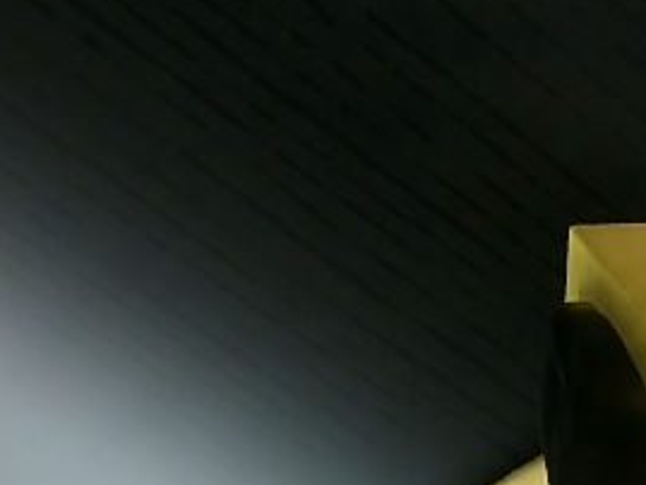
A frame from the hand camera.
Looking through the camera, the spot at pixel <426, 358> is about 159 millimetres away.
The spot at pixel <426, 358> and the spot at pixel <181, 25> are 74 millimetres apart.
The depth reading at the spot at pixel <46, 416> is 164 millimetres.
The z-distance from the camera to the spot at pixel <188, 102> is 144 millimetres.
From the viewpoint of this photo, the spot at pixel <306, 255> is 153 millimetres away.
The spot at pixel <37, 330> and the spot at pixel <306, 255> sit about 51 millimetres from each other.
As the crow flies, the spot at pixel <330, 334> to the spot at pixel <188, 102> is 49 millimetres.
